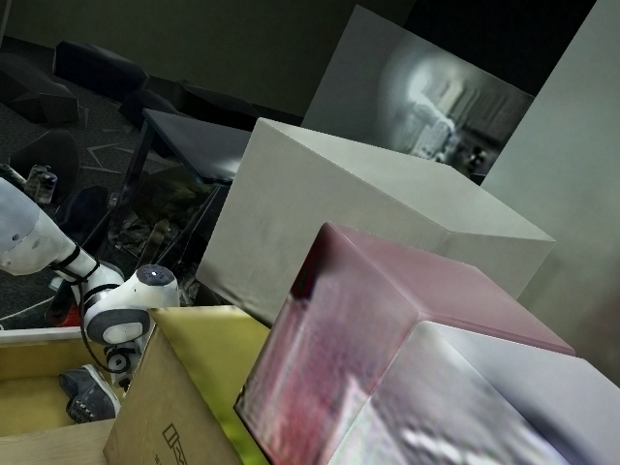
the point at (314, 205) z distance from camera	85.2 cm
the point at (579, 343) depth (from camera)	108.3 cm
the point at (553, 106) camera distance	114.6 cm
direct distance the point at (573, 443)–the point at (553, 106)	86.1 cm
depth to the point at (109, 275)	110.8 cm
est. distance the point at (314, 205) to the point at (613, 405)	46.5 cm
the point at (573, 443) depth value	44.5 cm
